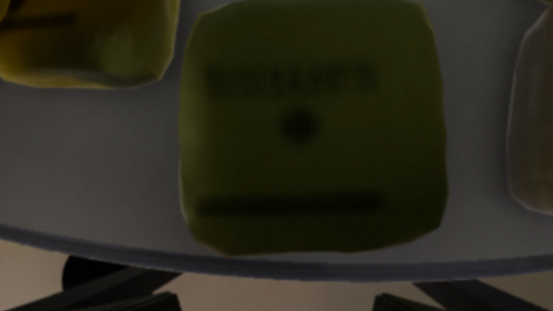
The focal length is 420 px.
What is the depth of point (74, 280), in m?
1.223
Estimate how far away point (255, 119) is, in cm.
15.0
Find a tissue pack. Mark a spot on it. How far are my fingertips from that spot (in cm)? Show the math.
Where the fingertips would meet: at (273, 291), depth ≈ 9.7 cm
Tissue pack: at (309, 145), depth ≈ 14.7 cm
Forward = object depth - fingertip depth = 14.7 - 9.7 = 5.0 cm
Right of the fingertips ≈ 1.1 cm
Down from the fingertips ≈ -3.2 cm
Straight-line distance = √(forward² + right² + down²) = √(5.0² + 1.1² + (-3.2)²) = 6.0 cm
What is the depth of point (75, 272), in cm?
122.9
